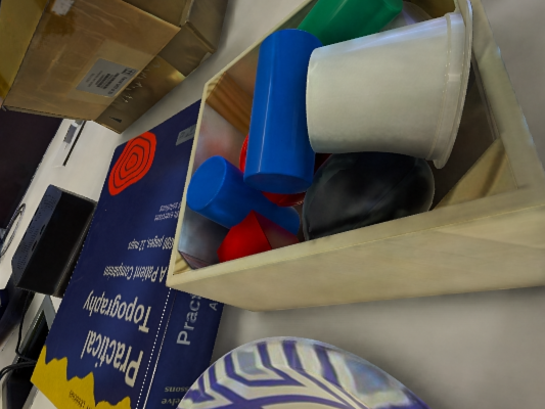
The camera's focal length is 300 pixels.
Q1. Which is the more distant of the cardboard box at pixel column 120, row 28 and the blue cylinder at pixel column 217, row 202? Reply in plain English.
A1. The cardboard box, I'd say.

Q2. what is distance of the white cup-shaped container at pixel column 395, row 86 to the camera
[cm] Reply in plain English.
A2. 9.8 cm or so.

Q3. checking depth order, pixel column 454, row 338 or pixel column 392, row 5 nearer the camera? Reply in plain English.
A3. The closer one is pixel column 454, row 338.

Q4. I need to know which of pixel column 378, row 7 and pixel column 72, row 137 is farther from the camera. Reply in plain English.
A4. Pixel column 72, row 137 is deeper.

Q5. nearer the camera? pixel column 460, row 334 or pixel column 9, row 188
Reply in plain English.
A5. Pixel column 460, row 334 is the nearer one.

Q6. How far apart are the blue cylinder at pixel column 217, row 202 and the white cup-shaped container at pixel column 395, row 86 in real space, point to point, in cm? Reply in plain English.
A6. My estimate is 8.1 cm.

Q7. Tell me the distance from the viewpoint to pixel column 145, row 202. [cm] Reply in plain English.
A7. 23.3 cm, roughly.

